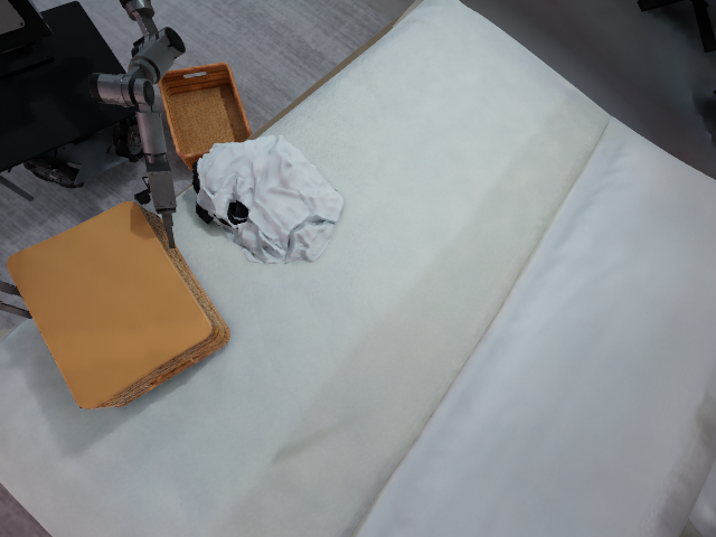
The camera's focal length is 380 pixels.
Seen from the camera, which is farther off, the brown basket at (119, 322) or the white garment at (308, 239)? Looks like the white garment.
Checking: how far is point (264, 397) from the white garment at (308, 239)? About 40.7 centimeters, straight-line.
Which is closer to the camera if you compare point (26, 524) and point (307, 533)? point (307, 533)
